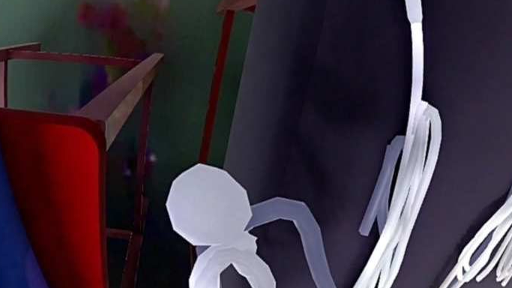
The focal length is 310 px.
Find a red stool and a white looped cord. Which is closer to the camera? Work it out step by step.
Red stool: at (52, 171), depth ≈ 14.8 cm
White looped cord: at (207, 207), depth ≈ 5.4 cm
Compare the depths: 5.4 < 14.8
Closer: white looped cord
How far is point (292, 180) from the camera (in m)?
0.105
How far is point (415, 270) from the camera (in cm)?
13.3
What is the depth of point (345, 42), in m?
0.086
